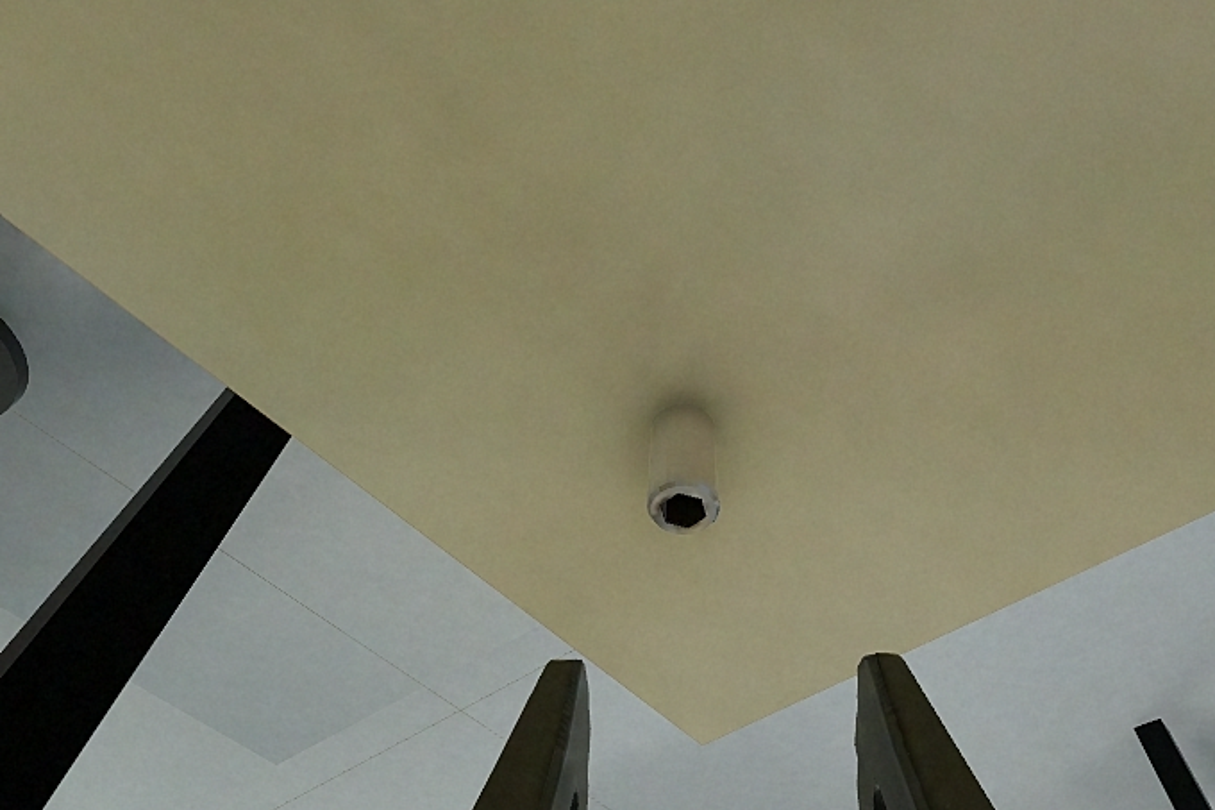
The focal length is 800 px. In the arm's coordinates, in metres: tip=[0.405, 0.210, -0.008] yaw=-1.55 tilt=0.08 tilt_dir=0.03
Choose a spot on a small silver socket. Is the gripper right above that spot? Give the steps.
Small silver socket: pixel (695, 481)
Going straight down, the gripper lands at: (712, 441)
Offset right in the image ≈ -0.004 m
Offset up in the image ≈ 0.009 m (measured parallel to the ground, though from here the point appears below the landing spot)
Image right, in the arm's axes = (cos(yaw), sin(yaw)) = (cos(-1.55), sin(-1.55)) = (0.021, -1.000)
Image up, in the arm's axes = (-sin(yaw), cos(yaw)) = (1.000, 0.021)
Move = offset right · image right + offset up · image up = -0.004 · (0.021, -1.000) + 0.009 · (1.000, 0.021) = (0.009, 0.004) m
Goal = tip + move = (0.405, 0.210) + (0.009, 0.004) = (0.414, 0.214) m
Length of the move = √(0.009² + 0.004²) = 0.010 m
Lined up (within 0.02 m)? 0.010 < 0.02, so yes
